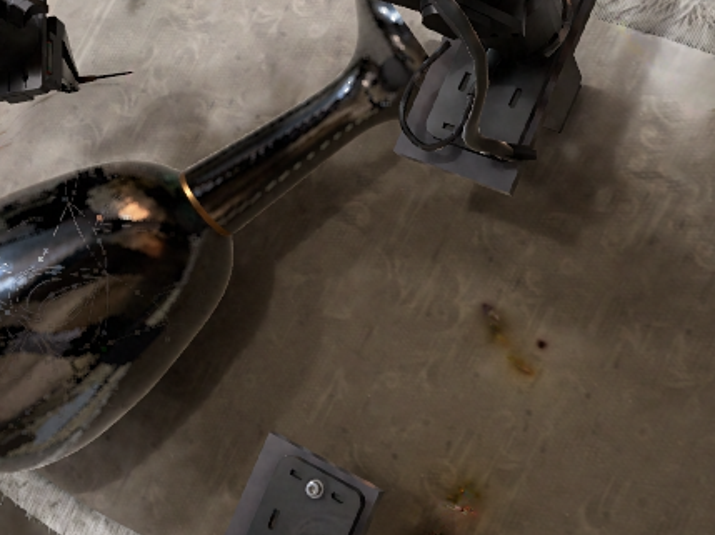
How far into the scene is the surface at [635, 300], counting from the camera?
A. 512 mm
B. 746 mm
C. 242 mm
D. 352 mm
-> B
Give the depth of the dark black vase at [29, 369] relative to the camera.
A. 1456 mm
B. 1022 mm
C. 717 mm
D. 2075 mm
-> C
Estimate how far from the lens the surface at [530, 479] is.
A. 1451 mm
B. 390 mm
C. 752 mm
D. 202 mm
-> C
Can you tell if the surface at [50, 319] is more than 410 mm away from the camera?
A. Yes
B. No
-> A
